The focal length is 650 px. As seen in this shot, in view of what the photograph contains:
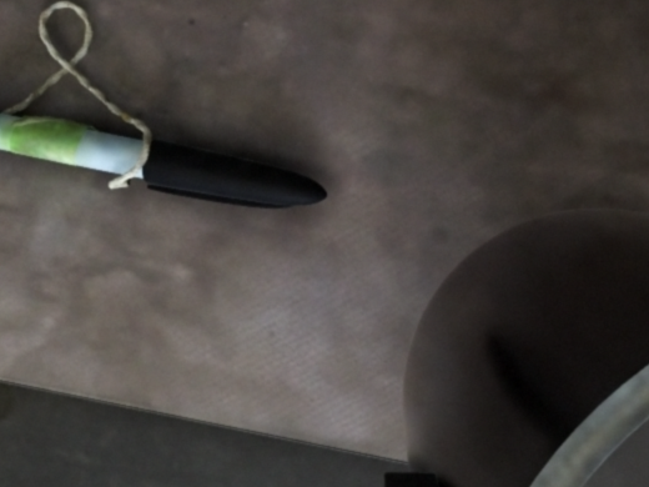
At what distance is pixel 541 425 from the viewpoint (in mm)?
60

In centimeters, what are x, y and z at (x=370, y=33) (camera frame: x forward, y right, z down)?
(18.9, 1.3, -6.2)

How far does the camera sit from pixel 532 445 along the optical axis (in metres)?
0.06

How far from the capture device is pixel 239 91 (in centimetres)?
19.4

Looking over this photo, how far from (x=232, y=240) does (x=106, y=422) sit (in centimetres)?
7.0

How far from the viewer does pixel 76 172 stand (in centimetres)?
20.1

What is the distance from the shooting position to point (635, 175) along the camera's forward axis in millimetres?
185

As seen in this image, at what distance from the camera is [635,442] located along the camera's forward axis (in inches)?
5.68

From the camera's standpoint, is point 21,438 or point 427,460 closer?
point 427,460

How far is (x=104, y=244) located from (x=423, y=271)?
9.6 cm

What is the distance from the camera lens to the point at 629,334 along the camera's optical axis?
0.199 ft

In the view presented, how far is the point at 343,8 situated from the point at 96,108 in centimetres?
7.9

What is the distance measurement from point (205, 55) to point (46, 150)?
0.05m

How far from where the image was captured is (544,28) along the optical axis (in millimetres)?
184

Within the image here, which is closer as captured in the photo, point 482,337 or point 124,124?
point 482,337

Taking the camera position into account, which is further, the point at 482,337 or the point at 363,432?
the point at 363,432

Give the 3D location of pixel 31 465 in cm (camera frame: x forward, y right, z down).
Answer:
(21.3, -9.0, 6.9)

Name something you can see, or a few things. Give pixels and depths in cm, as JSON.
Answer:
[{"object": "string", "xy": [146, 144], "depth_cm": 18.4}]
